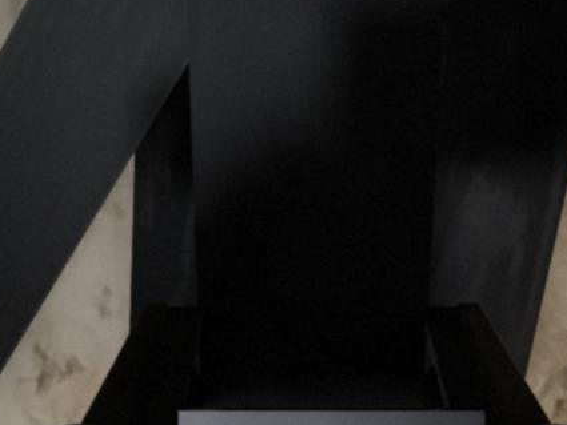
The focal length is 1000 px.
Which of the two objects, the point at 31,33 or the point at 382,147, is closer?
the point at 382,147

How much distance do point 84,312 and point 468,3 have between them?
7.00 inches

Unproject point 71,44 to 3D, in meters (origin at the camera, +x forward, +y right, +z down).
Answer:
(0.291, -0.062, -0.049)

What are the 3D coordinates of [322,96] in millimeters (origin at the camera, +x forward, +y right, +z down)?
(192, 7, -22)

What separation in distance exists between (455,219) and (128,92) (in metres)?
0.120

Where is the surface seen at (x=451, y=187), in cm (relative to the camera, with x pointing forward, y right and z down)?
(33.7, 5.7, -0.9)

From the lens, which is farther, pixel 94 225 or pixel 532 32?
pixel 94 225

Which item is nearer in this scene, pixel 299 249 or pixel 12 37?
pixel 299 249

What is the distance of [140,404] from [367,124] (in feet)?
0.224

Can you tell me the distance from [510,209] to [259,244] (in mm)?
159

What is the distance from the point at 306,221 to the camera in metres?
0.201

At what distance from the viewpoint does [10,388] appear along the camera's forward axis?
38.3 centimetres

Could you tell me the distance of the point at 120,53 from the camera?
29.2cm

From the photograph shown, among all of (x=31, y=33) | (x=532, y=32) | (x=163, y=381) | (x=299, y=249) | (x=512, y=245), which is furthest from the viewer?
(x=512, y=245)

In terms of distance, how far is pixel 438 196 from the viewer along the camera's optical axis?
338mm

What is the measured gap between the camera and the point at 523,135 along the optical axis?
330 millimetres

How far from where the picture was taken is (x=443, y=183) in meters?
0.336

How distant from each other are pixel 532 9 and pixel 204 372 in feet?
0.565

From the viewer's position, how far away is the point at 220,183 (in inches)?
7.81

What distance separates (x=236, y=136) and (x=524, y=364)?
0.203 metres

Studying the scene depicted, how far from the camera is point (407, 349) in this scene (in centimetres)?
21.0

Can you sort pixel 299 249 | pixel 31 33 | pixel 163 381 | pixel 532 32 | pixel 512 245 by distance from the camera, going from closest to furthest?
pixel 163 381 → pixel 299 249 → pixel 31 33 → pixel 532 32 → pixel 512 245

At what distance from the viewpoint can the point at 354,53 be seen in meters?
0.189
